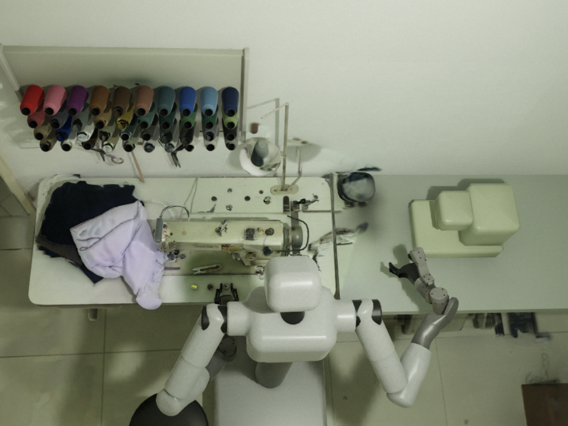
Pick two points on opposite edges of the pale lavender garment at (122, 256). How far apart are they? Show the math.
True size ≈ 39.0 cm
Edges: (104, 213), (145, 308)
Size in the image = √((145 − 104)² + (308 − 213)²) = 103 px
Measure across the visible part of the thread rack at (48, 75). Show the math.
True size ≈ 68.5 cm
Edges: (17, 97), (247, 101)
Size in the image = √((247 − 17)² + (101 − 97)²) = 230 px
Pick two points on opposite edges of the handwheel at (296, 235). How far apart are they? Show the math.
True size ≈ 8.3 cm
Edges: (296, 225), (297, 248)
Size in the image = √((297 − 296)² + (248 − 225)²) = 23 px
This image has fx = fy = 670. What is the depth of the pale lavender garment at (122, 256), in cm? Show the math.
Distance = focal length × true size ÷ size in the image = 670 × 39.0 ÷ 103 = 253.7 cm
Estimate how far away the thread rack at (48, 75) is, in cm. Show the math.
Distance = focal length × true size ÷ size in the image = 670 × 68.5 ÷ 230 = 199.5 cm
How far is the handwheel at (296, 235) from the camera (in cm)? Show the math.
Distance = focal length × true size ÷ size in the image = 670 × 8.3 ÷ 23 = 241.8 cm
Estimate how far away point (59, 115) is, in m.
1.996
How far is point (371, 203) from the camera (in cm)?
267.9
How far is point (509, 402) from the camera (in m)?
3.231
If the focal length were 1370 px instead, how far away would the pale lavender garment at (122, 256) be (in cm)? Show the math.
Distance = focal length × true size ÷ size in the image = 1370 × 39.0 ÷ 103 = 518.7 cm
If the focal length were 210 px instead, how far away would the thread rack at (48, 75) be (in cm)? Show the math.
Distance = focal length × true size ÷ size in the image = 210 × 68.5 ÷ 230 = 62.5 cm
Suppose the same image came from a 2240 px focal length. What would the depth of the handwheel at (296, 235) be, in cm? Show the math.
Distance = focal length × true size ÷ size in the image = 2240 × 8.3 ÷ 23 = 808.3 cm
